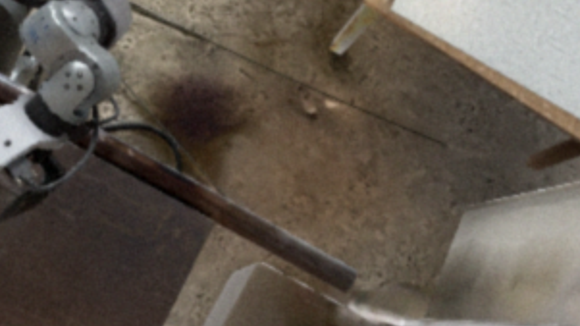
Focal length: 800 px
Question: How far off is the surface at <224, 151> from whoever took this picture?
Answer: 1.87 metres.

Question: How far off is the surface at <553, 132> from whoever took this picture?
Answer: 2.16 metres.

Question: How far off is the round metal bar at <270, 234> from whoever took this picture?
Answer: 1.08 metres.

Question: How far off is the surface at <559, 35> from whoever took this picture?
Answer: 1.84 metres.

